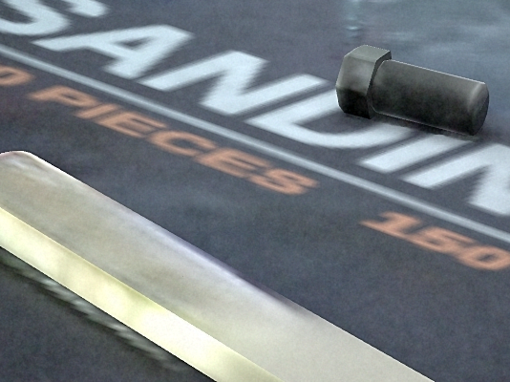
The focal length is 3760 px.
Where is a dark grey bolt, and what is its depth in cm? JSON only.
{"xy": [390, 88], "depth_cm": 61.1}
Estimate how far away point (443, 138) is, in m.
0.610
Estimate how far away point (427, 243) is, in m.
0.568
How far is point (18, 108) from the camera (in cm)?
60.9
